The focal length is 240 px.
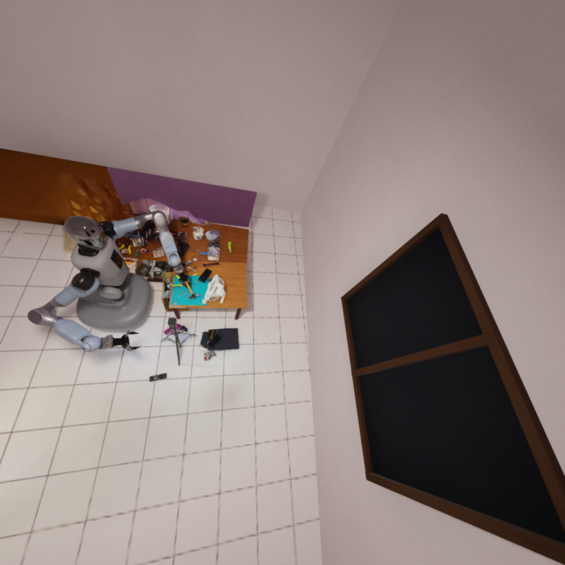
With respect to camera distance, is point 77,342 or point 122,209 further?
point 122,209

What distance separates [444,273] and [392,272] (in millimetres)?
375

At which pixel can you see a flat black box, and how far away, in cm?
[228,343], 245.8 cm

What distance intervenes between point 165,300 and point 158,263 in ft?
1.67

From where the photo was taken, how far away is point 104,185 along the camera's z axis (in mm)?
2699

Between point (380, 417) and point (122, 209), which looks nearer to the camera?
point (380, 417)

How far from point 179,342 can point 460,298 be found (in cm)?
217.8

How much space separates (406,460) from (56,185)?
3.86m

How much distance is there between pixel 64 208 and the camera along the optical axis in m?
2.45

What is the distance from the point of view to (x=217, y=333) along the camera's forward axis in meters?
2.48

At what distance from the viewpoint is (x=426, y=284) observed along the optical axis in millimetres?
1255

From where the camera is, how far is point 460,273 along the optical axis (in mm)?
1050

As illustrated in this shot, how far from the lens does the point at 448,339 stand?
1100 millimetres

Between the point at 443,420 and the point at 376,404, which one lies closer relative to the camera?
the point at 443,420

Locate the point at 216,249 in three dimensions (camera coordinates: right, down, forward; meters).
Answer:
(-0.675, -0.342, 2.447)

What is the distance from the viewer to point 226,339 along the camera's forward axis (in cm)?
247.3

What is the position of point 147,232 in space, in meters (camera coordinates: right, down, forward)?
(-1.302, -0.482, 2.307)

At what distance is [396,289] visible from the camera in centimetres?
146.3
